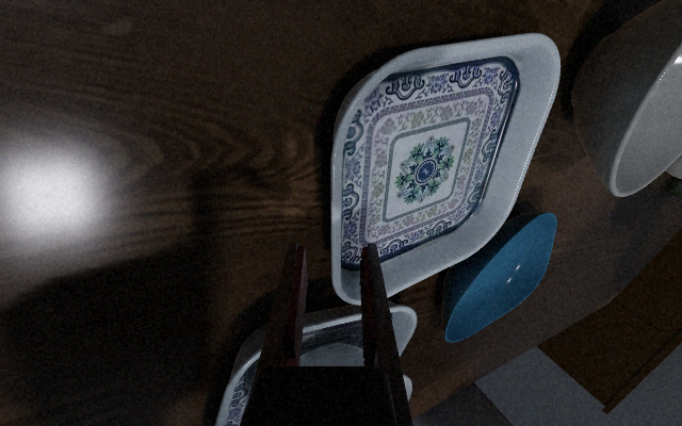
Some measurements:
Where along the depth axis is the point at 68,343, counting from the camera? The point at 68,343 sits about 153 mm away.
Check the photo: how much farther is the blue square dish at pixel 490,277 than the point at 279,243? My estimate is 169 mm.
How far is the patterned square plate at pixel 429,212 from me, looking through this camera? I'd estimate 235 mm.
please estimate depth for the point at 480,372 560 mm.
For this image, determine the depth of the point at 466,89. Depth: 190 mm.
